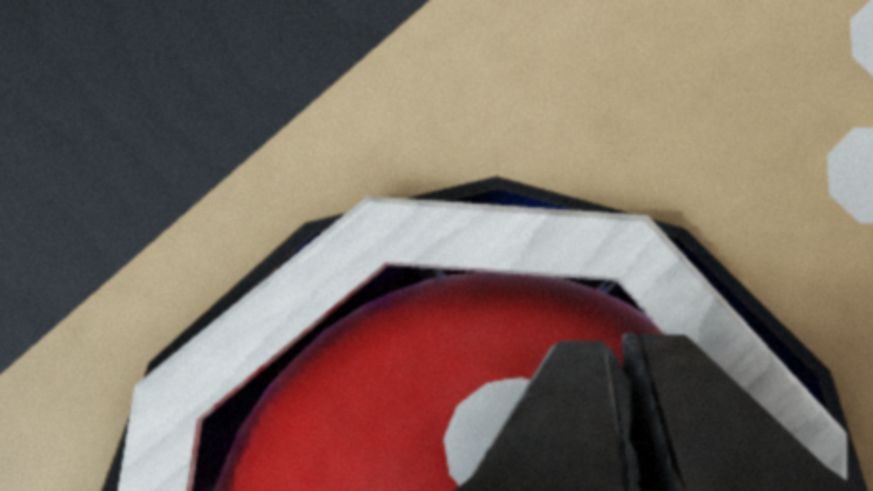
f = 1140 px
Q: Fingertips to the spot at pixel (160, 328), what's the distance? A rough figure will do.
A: 5 cm
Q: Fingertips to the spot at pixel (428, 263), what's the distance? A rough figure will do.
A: 3 cm
